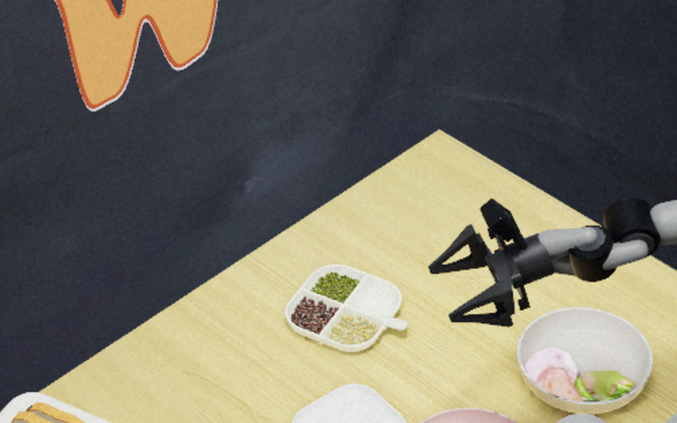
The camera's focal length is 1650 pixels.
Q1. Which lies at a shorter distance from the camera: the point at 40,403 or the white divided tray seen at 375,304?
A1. The point at 40,403.

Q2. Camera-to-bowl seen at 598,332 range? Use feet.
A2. 8.2 feet.

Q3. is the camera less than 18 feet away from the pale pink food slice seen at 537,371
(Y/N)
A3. Y.

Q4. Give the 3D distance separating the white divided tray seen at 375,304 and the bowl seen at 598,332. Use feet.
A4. 1.1 feet.

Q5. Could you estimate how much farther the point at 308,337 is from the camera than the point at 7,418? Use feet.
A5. 1.1 feet.

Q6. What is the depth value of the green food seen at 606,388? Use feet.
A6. 7.9 feet.

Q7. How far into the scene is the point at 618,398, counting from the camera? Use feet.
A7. 7.7 feet.

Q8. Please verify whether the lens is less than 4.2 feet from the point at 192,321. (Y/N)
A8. N.

